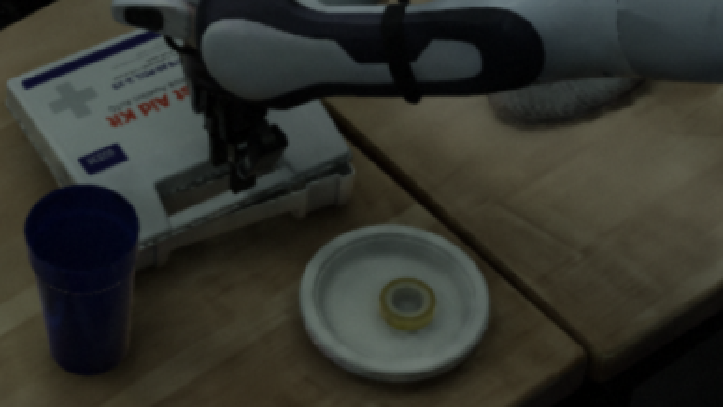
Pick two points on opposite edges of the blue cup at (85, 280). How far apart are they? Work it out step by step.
Real size ≈ 7.4 cm
Edge pixels: (35, 280), (132, 280)
Size in pixels = 132 - 35 = 97 px
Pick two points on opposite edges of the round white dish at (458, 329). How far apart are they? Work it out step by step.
Real size ≈ 15.4 cm
Edge pixels: (299, 303), (489, 303)
Size in pixels = 489 - 299 = 190 px
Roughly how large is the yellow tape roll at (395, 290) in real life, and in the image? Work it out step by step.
Real size ≈ 4.5 cm
Edge pixels: (379, 304), (434, 304)
Size in pixels = 434 - 379 = 55 px
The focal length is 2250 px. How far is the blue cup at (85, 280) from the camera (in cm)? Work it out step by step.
Distance from the camera = focal length × real size / size in pixels = 2250 × 7.4 / 97 = 171.6 cm
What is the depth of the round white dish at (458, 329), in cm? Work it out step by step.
Distance from the camera = focal length × real size / size in pixels = 2250 × 15.4 / 190 = 182.4 cm
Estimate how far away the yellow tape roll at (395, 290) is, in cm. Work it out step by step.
Distance from the camera = focal length × real size / size in pixels = 2250 × 4.5 / 55 = 184.1 cm
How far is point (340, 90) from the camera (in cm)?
150.8
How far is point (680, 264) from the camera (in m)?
1.88
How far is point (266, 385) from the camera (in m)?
1.80
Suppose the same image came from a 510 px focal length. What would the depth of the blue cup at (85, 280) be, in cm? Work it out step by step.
Distance from the camera = focal length × real size / size in pixels = 510 × 7.4 / 97 = 38.9 cm
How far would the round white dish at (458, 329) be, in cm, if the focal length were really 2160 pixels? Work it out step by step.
Distance from the camera = focal length × real size / size in pixels = 2160 × 15.4 / 190 = 175.1 cm
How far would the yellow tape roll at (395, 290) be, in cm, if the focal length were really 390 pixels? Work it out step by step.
Distance from the camera = focal length × real size / size in pixels = 390 × 4.5 / 55 = 31.9 cm
